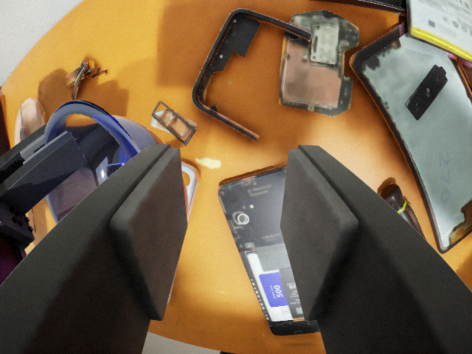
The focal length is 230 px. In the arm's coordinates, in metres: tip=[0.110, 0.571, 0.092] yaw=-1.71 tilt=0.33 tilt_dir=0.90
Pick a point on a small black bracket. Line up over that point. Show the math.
Small black bracket: pixel (434, 81)
Where the gripper would land: (272, 149)
Offset right in the picture ≈ 0.114 m
Offset up in the picture ≈ 0.057 m
Picture right, in the arm's axes = (cos(yaw), sin(yaw)) = (cos(-1.71), sin(-1.71)) = (-0.139, -0.990)
Picture up, in the arm's axes = (-sin(yaw), cos(yaw)) = (0.990, -0.139)
Move = offset right · picture right + offset up · picture up = 0.114 · (-0.139, -0.990) + 0.057 · (0.990, -0.139) = (0.041, -0.121) m
Target = tip + move = (0.110, 0.571) + (0.041, -0.121) = (0.151, 0.450) m
Distance to move = √(0.041² + (-0.121)²) = 0.128 m
Lined up to begin with (within 0.02 m)? 0.128 ≥ 0.02, so no
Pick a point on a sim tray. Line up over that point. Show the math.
Sim tray: pixel (164, 121)
Where the gripper would land: (272, 149)
Offset right in the picture ≈ -0.085 m
Offset up in the picture ≈ 0.020 m
Picture right, in the arm's axes = (cos(yaw), sin(yaw)) = (cos(-1.71), sin(-1.71)) = (-0.139, -0.990)
Picture up, in the arm's axes = (-sin(yaw), cos(yaw)) = (0.990, -0.139)
Move = offset right · picture right + offset up · picture up = -0.085 · (-0.139, -0.990) + 0.020 · (0.990, -0.139) = (0.032, 0.081) m
Target = tip + move = (0.110, 0.571) + (0.032, 0.081) = (0.142, 0.652) m
Distance to move = √(0.032² + 0.081²) = 0.087 m
Lined up to begin with (within 0.02 m)? 0.087 ≥ 0.02, so no
